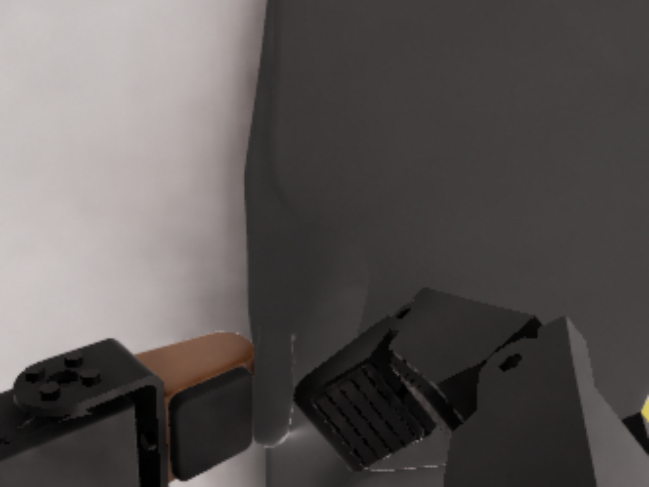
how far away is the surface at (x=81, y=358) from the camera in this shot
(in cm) 13.1 cm
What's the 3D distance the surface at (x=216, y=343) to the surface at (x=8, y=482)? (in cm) 5.4 cm
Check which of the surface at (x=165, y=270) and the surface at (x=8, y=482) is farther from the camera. the surface at (x=165, y=270)
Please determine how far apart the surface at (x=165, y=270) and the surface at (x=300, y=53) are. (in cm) 7.8 cm
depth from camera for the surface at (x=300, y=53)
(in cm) 14.0 cm
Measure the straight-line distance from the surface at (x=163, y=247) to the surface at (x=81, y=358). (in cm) 5.4 cm
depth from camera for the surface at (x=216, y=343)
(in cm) 15.4 cm
